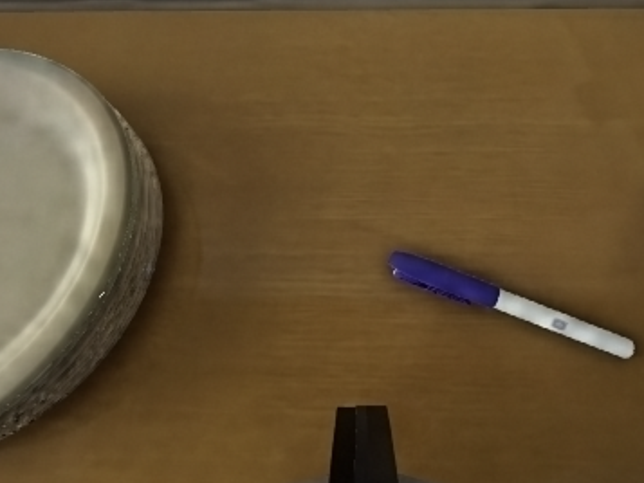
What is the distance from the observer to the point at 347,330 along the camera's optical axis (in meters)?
0.26

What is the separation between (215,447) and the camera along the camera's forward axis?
24.8 cm

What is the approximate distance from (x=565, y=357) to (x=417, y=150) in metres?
0.15

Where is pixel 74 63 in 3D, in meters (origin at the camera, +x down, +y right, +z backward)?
(-0.132, -0.180, -0.332)

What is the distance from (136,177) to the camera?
0.24m

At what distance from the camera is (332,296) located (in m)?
0.26

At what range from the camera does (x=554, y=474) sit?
8.95 inches

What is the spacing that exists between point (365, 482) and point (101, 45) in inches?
14.22

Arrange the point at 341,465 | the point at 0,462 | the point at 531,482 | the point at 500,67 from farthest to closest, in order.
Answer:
the point at 500,67 → the point at 0,462 → the point at 531,482 → the point at 341,465

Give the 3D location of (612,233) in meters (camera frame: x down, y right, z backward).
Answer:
(-0.005, 0.178, -0.258)

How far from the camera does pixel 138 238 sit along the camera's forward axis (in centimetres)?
24.3

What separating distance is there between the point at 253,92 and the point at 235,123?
0.03 m

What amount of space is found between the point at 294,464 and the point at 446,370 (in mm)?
93

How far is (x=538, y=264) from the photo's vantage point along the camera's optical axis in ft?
0.84

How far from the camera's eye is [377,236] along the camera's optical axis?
27.2cm

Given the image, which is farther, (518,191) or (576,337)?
(518,191)

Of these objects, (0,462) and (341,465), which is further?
(0,462)
